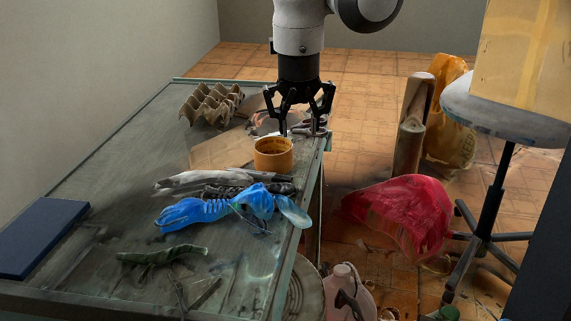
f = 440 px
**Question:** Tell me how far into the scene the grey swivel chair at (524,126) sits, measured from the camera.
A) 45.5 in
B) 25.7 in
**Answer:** A)

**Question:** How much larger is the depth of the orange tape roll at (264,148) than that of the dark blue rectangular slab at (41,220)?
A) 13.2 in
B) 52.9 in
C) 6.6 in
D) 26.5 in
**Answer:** C)

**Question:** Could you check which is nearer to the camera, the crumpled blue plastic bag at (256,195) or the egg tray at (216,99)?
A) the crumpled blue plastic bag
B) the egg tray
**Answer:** A)

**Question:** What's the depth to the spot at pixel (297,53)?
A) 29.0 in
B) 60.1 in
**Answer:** A)

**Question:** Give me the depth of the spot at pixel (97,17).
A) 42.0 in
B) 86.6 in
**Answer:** B)

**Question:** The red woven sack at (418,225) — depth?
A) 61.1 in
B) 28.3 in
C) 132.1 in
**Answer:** A)

